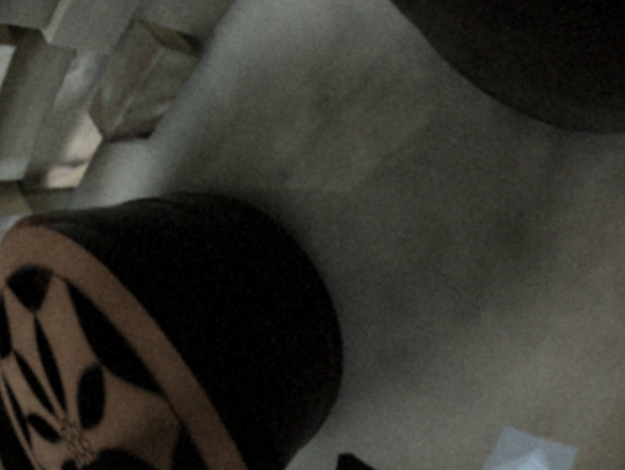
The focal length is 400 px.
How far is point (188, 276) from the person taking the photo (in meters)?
0.102

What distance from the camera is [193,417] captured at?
0.067 metres

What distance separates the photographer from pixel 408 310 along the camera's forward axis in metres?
0.135

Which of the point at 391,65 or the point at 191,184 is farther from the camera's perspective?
the point at 191,184

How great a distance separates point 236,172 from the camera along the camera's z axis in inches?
6.17

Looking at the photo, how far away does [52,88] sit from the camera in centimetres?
13.8

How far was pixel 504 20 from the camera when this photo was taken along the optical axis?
37mm

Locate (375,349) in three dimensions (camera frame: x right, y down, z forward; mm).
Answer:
(24, 42, 143)

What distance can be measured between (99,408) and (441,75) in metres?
0.146

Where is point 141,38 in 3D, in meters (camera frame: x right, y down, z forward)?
(-0.068, -0.080, 0.136)

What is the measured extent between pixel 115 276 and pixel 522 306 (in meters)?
0.120

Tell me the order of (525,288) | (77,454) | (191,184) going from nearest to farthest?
(77,454) < (525,288) < (191,184)

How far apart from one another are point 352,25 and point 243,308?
0.102m

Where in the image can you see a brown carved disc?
(138,417)

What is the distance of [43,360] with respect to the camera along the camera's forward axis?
0.310ft

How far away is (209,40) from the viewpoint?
0.152 meters

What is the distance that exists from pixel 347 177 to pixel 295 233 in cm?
2.9

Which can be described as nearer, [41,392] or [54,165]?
[41,392]
